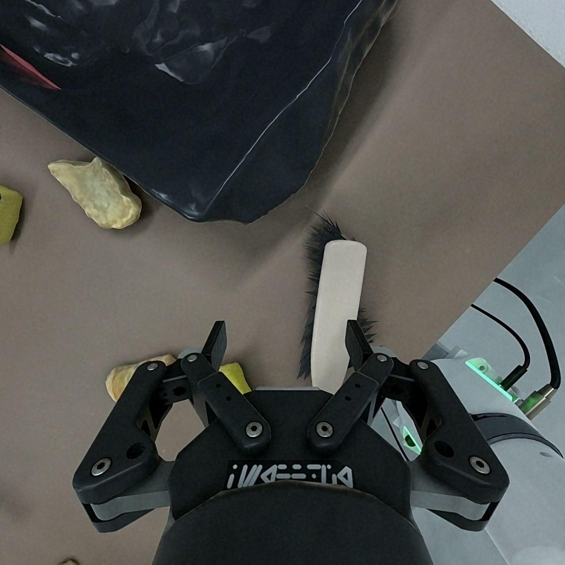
Question: How much more forward travel do the fingers need to be level with the hand brush at (x=343, y=283)? Answer in a sentence.
Answer: Along the tool axis, the hand brush at (x=343, y=283) sits beyond the tool tip by 41 mm.

Question: How much more forward travel do the fingers need to be level with the cream food chunk at (x=91, y=186)? Answer in a sentence.
Answer: Along the tool axis, the cream food chunk at (x=91, y=186) sits beyond the tool tip by 89 mm.

Question: How much more forward travel do the fingers need to be level with the point at (x=270, y=268)? Answer in a sentence.
Answer: Along the tool axis, the point at (x=270, y=268) sits beyond the tool tip by 95 mm.

Question: How much more forward travel do the fingers need to be level with the point at (x=399, y=249)? Answer in a sentence.
Answer: Along the tool axis, the point at (x=399, y=249) sits beyond the tool tip by 96 mm.

Question: How much more forward travel do the fingers need to be level with the point at (x=54, y=420)? Answer in a sentence.
Answer: Along the tool axis, the point at (x=54, y=420) sits beyond the tool tip by 65 mm.

Question: Is moving up or moving down in the wrist cam view what aims the gripper at the cream food chunk at (x=91, y=186)? Answer in a sentence.
Answer: Seen from the hand camera, aiming at the cream food chunk at (x=91, y=186) calls for a shift up.

